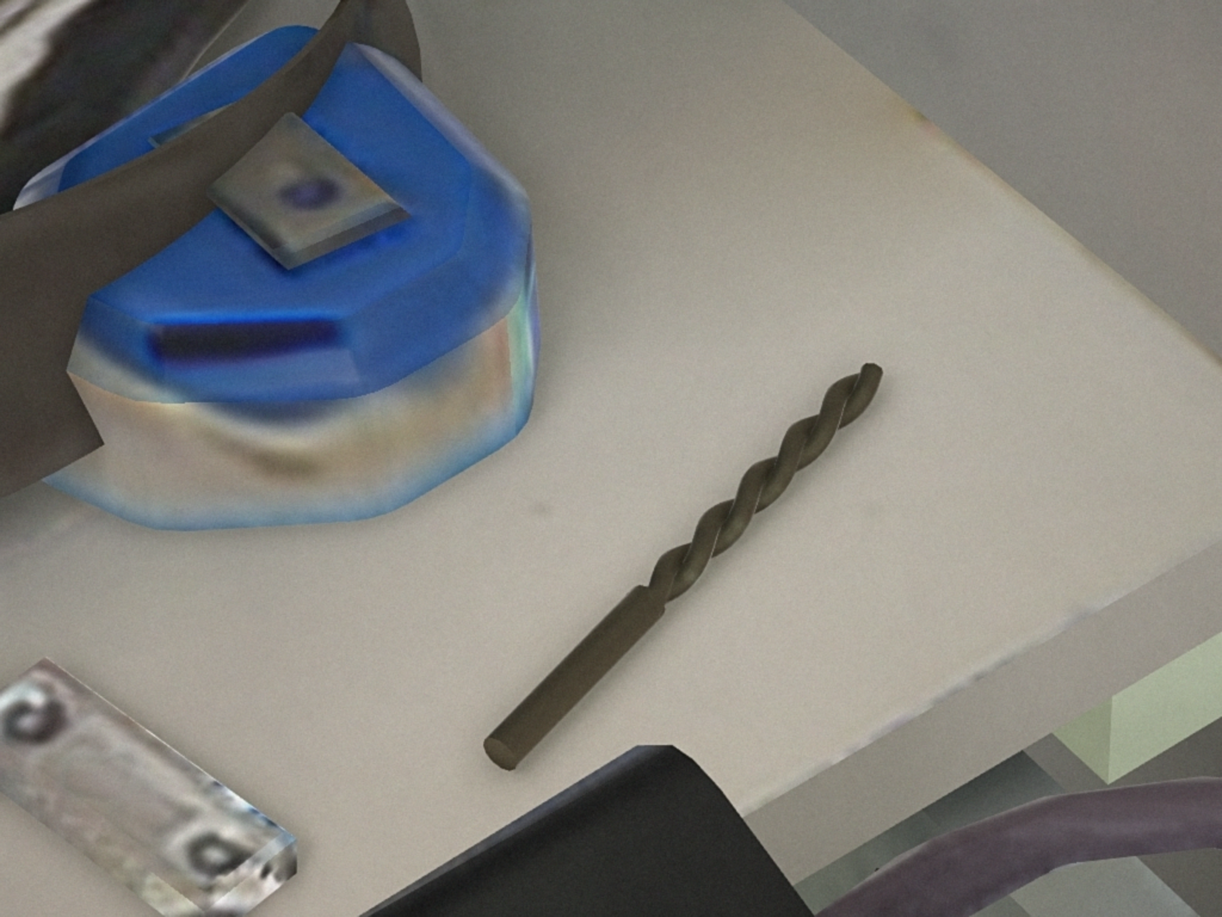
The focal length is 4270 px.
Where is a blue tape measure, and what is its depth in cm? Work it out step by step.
Pixel: (363, 262)
Edges: (140, 525), (504, 167)
Size in the image = sqrt((504 - 140)^2 + (525 - 167)^2) = 511 px
Real size ≈ 6.7 cm
Distance = focal length * real size / size in the image = 4270 * 6.7 / 511 = 56.0 cm
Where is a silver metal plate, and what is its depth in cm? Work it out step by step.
Pixel: (199, 831)
Edges: (90, 860), (171, 748)
Size in the image = sqrt((171 - 90)^2 + (860 - 748)^2) = 138 px
Real size ≈ 1.7 cm
Distance = focal length * real size / size in the image = 4270 * 1.7 / 138 = 52.6 cm
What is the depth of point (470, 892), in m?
0.314
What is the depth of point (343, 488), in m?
0.549
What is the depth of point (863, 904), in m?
0.406
